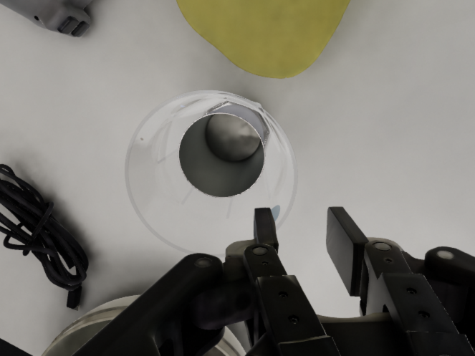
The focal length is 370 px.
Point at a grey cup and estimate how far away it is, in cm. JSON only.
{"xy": [236, 149], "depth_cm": 33.8}
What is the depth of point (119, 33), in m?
0.33
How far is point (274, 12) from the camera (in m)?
0.26
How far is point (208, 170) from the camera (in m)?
0.30
